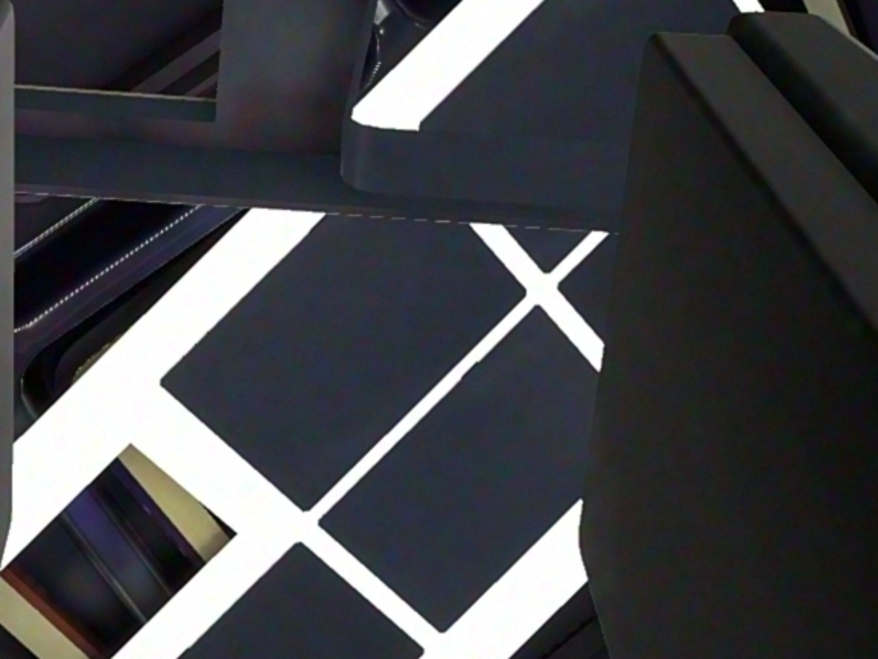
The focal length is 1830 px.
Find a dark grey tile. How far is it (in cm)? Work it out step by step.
Position in the image: (443, 513)
Opposite edges: (379, 579), (593, 365)
Apparent size = √((593 − 379)² + (579 − 365)²) = 303 px
Real size ≈ 4.1 cm
Depth = focal length × real size ÷ apparent size = 1830 × 4.1 ÷ 303 = 24.8 cm
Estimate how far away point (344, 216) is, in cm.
22.2
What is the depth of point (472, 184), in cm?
12.8
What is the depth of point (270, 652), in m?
0.24
